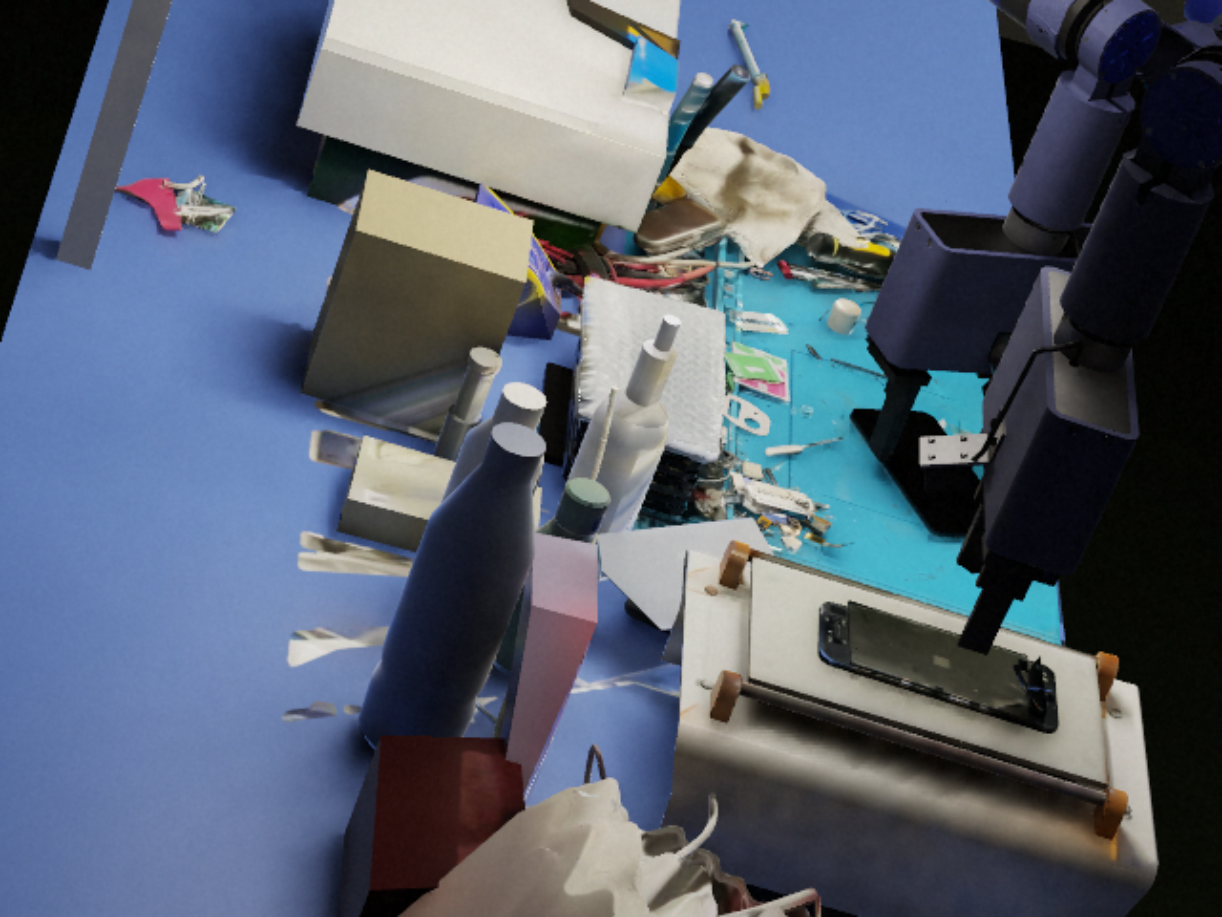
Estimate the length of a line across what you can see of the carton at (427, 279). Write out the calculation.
True span ≈ 13.3 cm
Opposite edges: (384, 418), (454, 196)
Span in pixels = √((454 - 384)² + (418 - 196)²) = 233 px
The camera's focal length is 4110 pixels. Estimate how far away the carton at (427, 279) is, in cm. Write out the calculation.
Depth = focal length × true span / span in pixels = 4110 × 13.3 / 233 = 234.6 cm
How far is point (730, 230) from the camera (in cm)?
264.7
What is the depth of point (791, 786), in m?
2.050
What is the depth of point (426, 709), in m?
2.071
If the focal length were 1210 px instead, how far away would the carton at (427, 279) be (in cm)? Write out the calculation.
Depth = focal length × true span / span in pixels = 1210 × 13.3 / 233 = 69.1 cm
